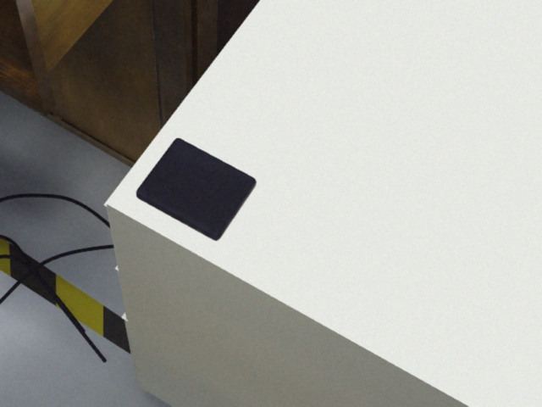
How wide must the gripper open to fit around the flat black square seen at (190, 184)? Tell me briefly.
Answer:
The flat black square seen at (190, 184) is approximately 7.4cm in width.
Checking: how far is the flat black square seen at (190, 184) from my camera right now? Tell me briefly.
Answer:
The flat black square seen at (190, 184) sits 72.5cm from the camera.
